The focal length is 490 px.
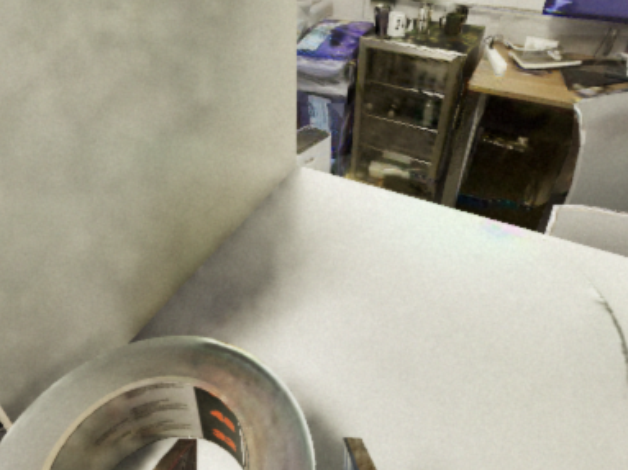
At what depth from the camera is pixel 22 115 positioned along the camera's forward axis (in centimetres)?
18.1

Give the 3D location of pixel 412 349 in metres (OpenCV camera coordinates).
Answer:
(0.057, 0.067, 0.297)

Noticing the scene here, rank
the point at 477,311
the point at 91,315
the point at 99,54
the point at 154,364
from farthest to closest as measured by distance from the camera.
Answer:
the point at 477,311 > the point at 91,315 > the point at 154,364 > the point at 99,54

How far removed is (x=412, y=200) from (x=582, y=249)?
129mm

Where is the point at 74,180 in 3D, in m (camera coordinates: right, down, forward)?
(-0.109, -0.025, 0.215)

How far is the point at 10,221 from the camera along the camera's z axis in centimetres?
19.2

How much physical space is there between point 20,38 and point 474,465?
0.272 metres

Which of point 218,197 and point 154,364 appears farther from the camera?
point 218,197

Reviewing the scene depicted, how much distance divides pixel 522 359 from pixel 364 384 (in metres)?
0.095

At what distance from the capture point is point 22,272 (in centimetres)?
20.5

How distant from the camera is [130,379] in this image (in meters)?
0.220

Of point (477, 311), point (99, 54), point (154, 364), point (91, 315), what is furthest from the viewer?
point (477, 311)

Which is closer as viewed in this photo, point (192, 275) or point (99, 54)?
point (99, 54)

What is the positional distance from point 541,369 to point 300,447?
0.163 meters

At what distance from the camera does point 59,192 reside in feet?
0.686

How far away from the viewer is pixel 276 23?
0.334m

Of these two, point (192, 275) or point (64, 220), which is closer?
point (64, 220)

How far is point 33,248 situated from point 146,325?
0.110 m

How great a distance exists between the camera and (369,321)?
0.311m

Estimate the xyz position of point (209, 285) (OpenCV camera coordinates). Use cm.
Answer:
(-7.2, 3.3, 32.9)

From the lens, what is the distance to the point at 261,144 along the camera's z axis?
371mm

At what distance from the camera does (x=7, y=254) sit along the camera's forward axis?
19.5cm

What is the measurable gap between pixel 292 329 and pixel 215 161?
12.0 cm
